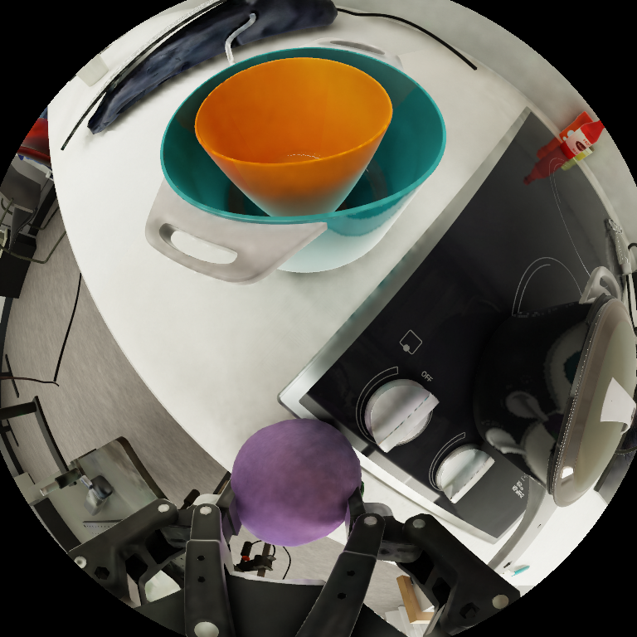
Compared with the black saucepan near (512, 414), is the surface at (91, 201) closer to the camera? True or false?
False.
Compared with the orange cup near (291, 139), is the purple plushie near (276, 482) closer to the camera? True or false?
True.
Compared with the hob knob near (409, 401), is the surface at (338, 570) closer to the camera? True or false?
True.
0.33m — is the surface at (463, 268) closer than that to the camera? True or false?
True.
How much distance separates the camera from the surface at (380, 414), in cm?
12
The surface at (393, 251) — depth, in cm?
14
